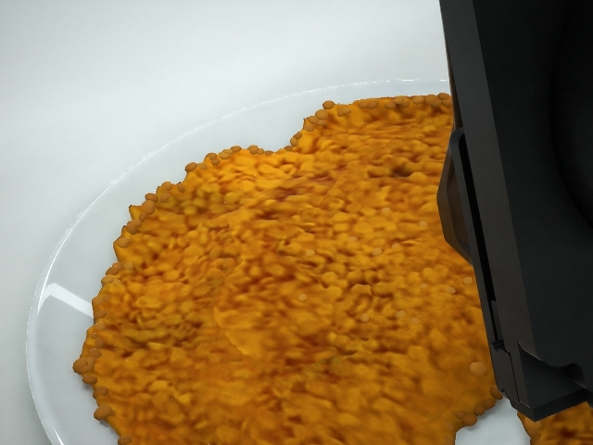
As far as I can tell, pixel (335, 158) is 37.6 centimeters from the camera.
Comparing how far pixel (107, 50) and pixel (271, 204) are from the camera, the nearer is pixel (271, 204).
Pixel (509, 53) is at a depth of 18.7 centimeters.
The vector from pixel (271, 204) to pixel (335, 158) has a length of 2.8 centimeters.
